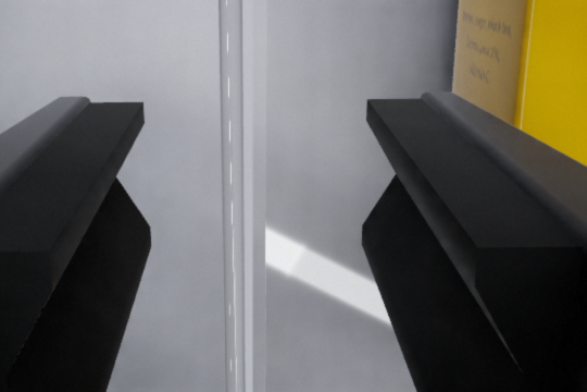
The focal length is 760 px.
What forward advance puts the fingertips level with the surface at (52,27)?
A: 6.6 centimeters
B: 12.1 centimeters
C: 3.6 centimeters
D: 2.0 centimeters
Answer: A
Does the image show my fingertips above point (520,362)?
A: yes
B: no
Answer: A
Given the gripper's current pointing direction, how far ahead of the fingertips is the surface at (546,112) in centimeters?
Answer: 1.7 centimeters
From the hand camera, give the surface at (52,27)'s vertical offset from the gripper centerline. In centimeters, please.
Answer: 1.3 centimeters up
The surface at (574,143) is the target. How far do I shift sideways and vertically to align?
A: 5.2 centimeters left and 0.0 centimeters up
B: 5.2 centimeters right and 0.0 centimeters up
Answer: B
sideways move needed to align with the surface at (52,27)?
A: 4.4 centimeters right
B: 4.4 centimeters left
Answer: B
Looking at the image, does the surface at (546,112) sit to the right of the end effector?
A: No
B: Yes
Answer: B
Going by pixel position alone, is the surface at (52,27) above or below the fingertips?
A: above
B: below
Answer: A
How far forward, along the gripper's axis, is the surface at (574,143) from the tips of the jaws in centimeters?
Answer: 1.7 centimeters
